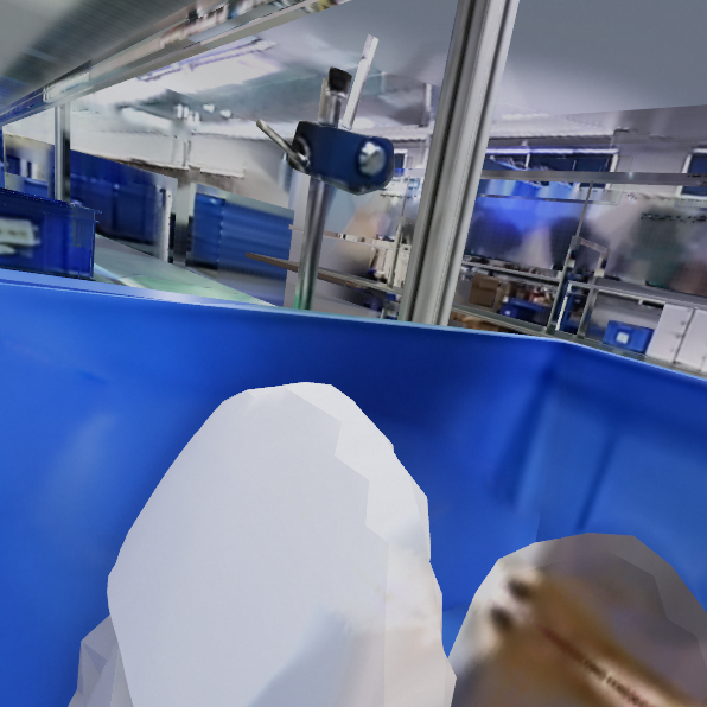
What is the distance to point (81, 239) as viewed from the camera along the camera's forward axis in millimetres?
1400

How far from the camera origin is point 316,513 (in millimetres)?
104

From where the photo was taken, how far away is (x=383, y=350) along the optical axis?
0.22 metres

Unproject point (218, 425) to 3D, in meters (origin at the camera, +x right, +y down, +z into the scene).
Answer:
(-0.039, 0.023, 0.161)

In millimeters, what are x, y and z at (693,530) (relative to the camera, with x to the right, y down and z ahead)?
(171, 89, 229)

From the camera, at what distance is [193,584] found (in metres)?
0.12

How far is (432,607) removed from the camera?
8.2 centimetres

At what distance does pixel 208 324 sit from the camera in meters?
0.18

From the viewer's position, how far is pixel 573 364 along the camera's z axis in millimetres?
286

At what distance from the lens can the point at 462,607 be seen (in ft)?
0.91

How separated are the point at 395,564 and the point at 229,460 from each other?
0.233 feet

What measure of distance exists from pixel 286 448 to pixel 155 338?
0.223 feet

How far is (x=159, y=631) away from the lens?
0.12 meters

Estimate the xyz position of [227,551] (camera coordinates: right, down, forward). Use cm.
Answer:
(-2.9, 4.7, 12.0)

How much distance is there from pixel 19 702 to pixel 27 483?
0.242ft

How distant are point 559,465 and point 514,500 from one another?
0.117 ft
